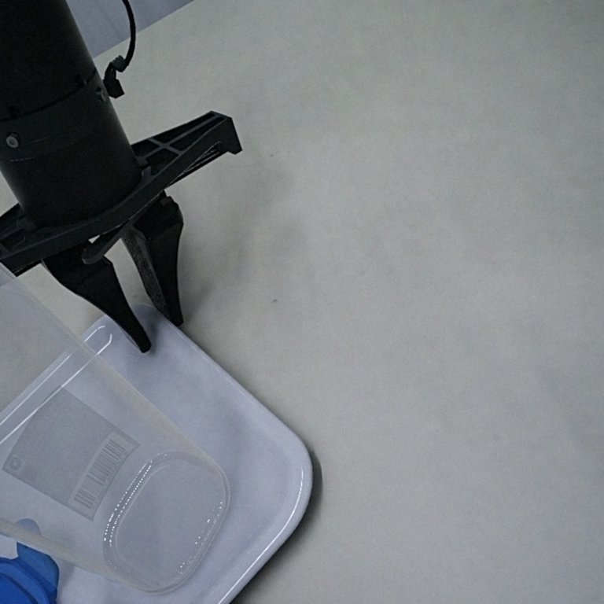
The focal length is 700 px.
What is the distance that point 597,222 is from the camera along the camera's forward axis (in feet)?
1.02

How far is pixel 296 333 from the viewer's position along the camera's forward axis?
1.141 ft

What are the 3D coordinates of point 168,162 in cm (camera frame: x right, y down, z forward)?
(-6.5, -6.9, 34.4)

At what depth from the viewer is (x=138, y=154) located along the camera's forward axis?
1.178 ft

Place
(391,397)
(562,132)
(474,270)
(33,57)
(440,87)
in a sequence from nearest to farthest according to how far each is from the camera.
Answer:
1. (33,57)
2. (391,397)
3. (474,270)
4. (562,132)
5. (440,87)

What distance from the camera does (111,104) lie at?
309 mm

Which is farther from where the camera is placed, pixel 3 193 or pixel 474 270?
pixel 3 193

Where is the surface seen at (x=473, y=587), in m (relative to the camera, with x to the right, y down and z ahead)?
(0.059, 0.098, 0.240)

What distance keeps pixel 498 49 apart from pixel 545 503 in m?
0.28

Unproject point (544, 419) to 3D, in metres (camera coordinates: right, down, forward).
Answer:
(0.092, 0.045, 0.265)

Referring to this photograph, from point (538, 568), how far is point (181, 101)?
1.437 ft

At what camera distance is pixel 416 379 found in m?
0.30

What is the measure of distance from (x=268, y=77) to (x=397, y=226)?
0.21m

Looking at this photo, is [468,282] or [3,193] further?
[3,193]

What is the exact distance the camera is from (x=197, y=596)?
0.919ft

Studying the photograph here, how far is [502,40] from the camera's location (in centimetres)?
42.0

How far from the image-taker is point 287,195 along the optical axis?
0.42 meters

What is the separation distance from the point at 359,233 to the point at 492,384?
0.12 metres

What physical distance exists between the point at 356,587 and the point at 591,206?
7.65 inches

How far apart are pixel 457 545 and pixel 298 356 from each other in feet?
0.40

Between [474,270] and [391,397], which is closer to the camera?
[391,397]

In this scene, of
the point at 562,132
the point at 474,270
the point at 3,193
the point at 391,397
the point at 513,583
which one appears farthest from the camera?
the point at 3,193

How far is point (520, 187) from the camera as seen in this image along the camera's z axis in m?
0.34
